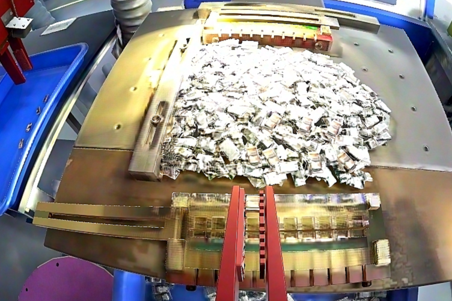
The slotted metal bar at <158, 109> sideways from the fingers: how far? No need to be exact.
Left 8cm.
The long slotted fixture at <309, 32> sideways from the fingers: how far? No need to be exact.
Right 6cm.
How far does the camera sit from the slotted metal bar at <158, 109>? No need to be exact.
~21cm.
